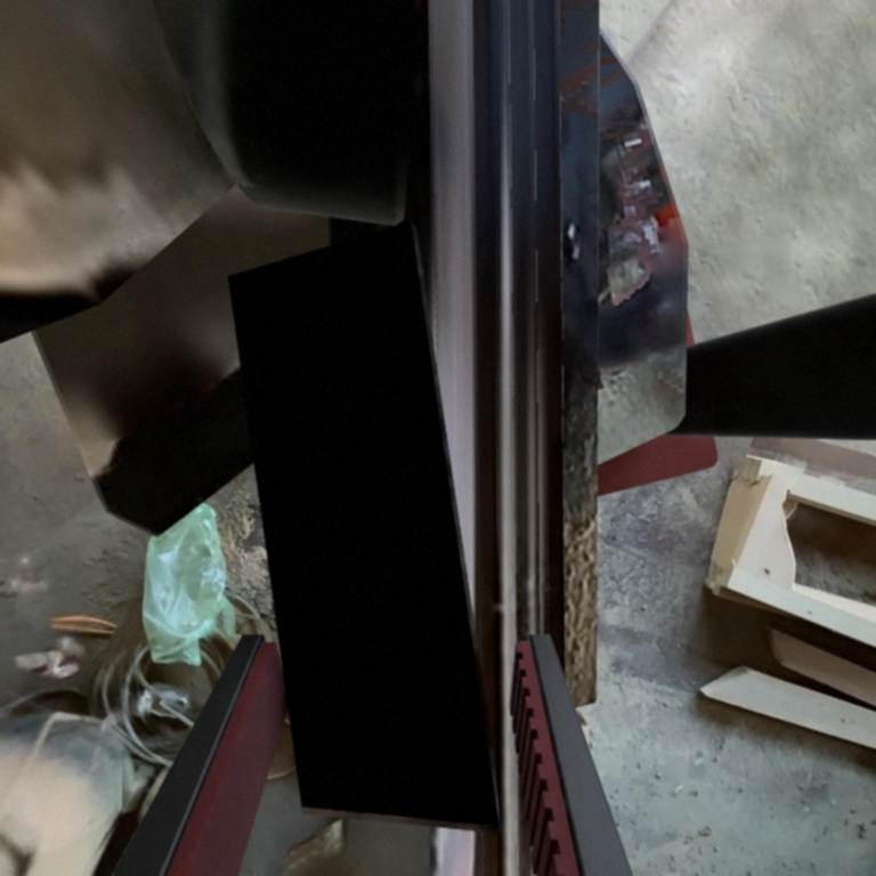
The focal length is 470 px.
Which side of the fingers is the surface at (x=496, y=731) on, and how far over?
[A] 25 mm to the right
[B] 25 mm to the left
Answer:
A
For a straight-on approach to the surface at (x=269, y=524), what lateral and vertical repositioning does the gripper need first?
[A] 29 mm to the left, 31 mm up
[B] 29 mm to the right, 31 mm down
[C] 29 mm to the left, 31 mm down
[D] 29 mm to the right, 31 mm up
Answer:
A
In the left-right direction, how far is the surface at (x=338, y=534) from the fingers? [millimetres]
Answer:
12 mm to the left
Say the depth of the surface at (x=496, y=731).
[A] 77 mm
[B] 205 mm
[C] 126 mm
Answer:
C
how far ahead along the gripper direction is the surface at (x=269, y=524)
[millimetres]
Answer:
13 mm
